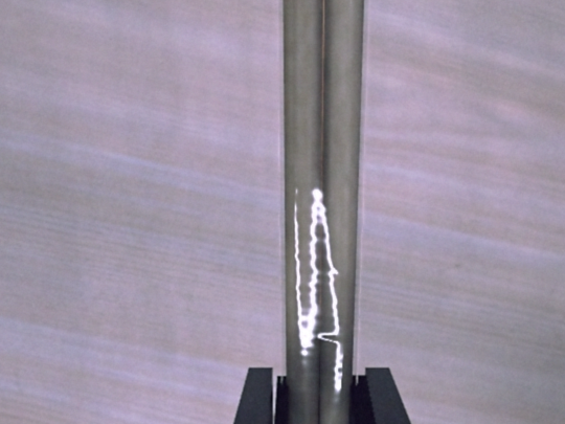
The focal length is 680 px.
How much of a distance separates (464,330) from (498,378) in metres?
0.029

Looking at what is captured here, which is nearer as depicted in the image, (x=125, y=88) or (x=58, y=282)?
(x=125, y=88)

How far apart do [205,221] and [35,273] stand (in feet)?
0.239

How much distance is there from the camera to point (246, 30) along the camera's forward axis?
239 mm

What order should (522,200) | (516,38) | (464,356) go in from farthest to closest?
1. (464,356)
2. (522,200)
3. (516,38)

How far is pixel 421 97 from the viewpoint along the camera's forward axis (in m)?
0.246

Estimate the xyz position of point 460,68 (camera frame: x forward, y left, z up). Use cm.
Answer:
(24.2, -6.4, 5.2)

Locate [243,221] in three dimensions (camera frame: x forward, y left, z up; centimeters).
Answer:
(26.5, 1.5, -0.4)

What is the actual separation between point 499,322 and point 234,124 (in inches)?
5.34

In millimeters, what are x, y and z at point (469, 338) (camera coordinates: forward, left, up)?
(281, -78, -53)

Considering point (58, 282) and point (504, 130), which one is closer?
point (504, 130)

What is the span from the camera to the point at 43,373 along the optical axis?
29.0cm

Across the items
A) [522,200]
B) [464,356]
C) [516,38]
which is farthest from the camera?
[464,356]

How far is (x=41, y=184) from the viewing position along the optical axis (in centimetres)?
26.1

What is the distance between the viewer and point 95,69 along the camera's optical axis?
24.5cm

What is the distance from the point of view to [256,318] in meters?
0.280

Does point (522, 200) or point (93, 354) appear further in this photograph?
point (93, 354)

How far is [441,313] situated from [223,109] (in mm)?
121

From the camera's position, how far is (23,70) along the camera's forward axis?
0.806ft

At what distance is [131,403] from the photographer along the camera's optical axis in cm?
29.5

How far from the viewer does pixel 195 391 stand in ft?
0.960

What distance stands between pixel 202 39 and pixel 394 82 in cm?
7.1

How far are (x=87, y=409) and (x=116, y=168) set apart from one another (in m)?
0.112
